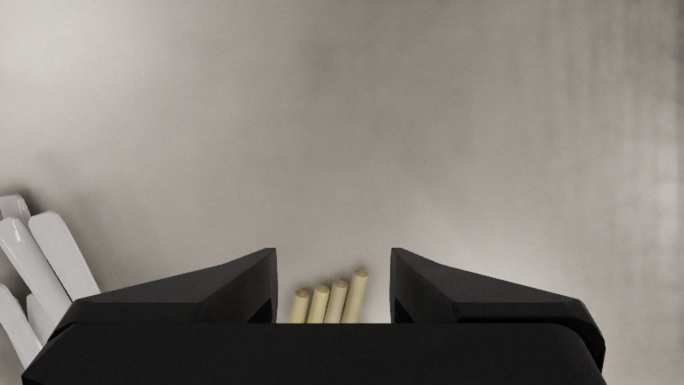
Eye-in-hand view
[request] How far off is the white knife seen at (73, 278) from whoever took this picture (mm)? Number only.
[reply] 231
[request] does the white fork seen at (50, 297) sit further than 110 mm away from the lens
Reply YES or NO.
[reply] YES
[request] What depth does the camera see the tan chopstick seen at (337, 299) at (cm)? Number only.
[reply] 25
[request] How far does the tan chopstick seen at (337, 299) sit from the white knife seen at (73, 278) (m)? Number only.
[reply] 0.09
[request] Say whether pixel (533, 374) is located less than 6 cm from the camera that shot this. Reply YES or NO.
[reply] NO
